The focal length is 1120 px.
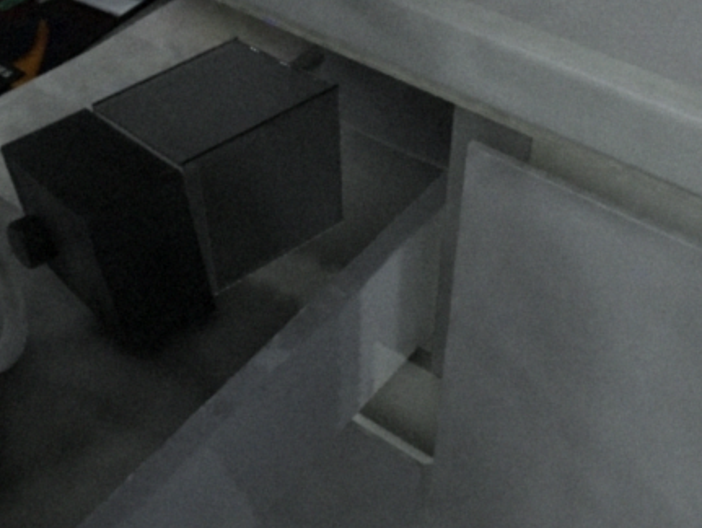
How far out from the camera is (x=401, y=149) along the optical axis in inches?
23.45

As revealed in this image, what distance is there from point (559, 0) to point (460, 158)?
0.289 ft

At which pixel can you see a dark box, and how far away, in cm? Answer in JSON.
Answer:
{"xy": [289, 145], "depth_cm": 52.1}

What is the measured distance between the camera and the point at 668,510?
0.460m

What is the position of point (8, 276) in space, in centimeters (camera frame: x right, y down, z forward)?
(-14.7, 0.5, 47.4)

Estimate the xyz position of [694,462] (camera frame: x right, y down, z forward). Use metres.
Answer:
(0.132, 0.076, 0.433)

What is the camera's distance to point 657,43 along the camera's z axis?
0.358 meters

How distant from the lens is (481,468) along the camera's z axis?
1.731ft

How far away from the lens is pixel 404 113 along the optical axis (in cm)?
57.0

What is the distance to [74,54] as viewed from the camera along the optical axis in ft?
2.248

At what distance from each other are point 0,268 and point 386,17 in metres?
0.202

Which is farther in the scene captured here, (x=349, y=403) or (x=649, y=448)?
(x=349, y=403)

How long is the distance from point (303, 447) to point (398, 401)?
0.344 ft

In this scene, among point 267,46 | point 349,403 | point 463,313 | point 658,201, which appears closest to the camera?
point 658,201

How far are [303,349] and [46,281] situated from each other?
7.01 inches

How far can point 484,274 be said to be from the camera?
44.4cm

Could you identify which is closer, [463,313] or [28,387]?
[463,313]

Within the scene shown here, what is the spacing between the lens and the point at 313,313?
448 mm
